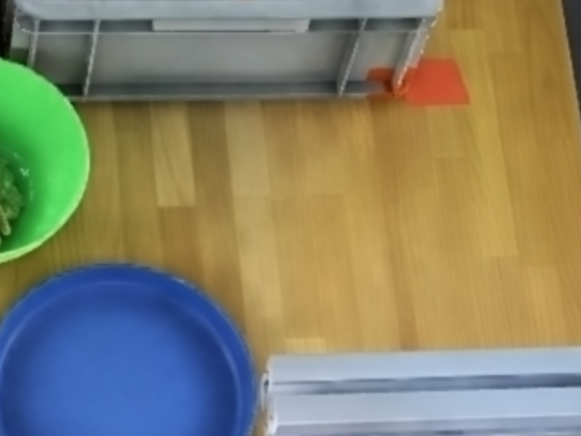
Between the blue dish @ <92, 420> and the spot at <533, 309>, the distance is 0.3 m.
Checking the blue dish @ <92, 420> against the spot at <572, 401>, the farther from the camera turns out to be the blue dish @ <92, 420>.
Looking through the camera, the spot at <520, 293> is about 2.1 m away.
From where the picture was taken, the spot at <169, 332> is about 2.0 m away.
